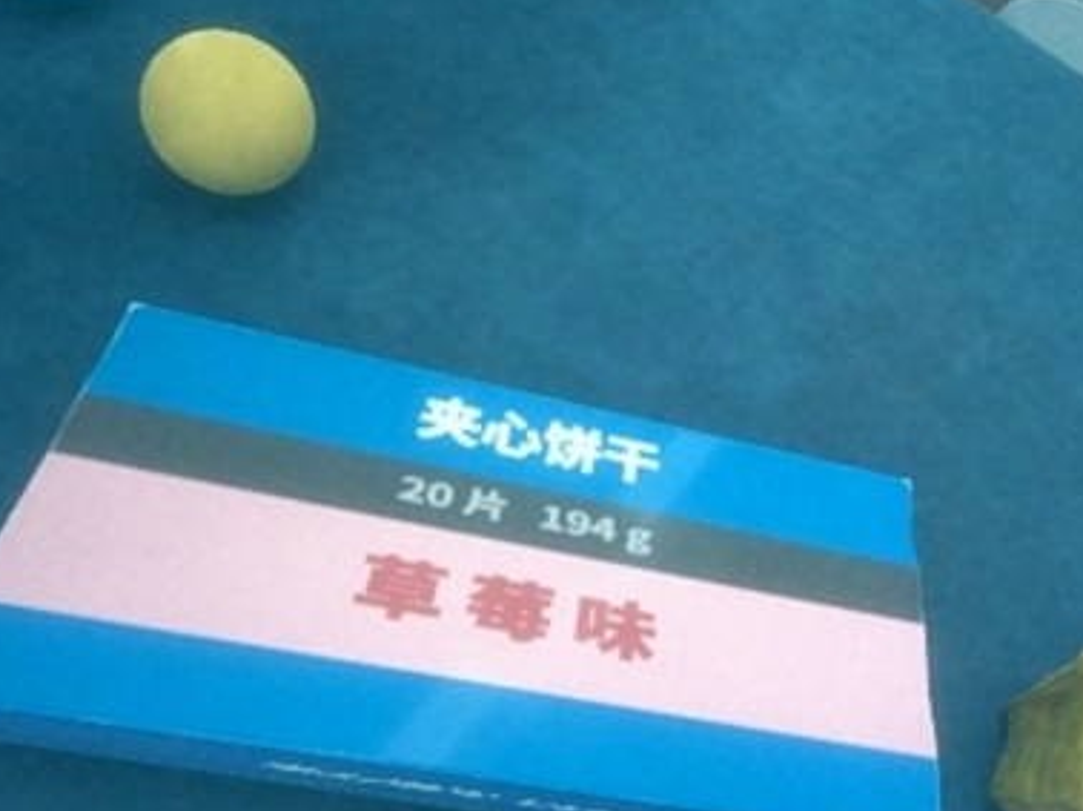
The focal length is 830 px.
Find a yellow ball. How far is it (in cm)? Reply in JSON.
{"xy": [242, 101], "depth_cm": 24.4}
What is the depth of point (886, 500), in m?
0.22
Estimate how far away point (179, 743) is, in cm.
15.8
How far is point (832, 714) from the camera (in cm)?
18.6
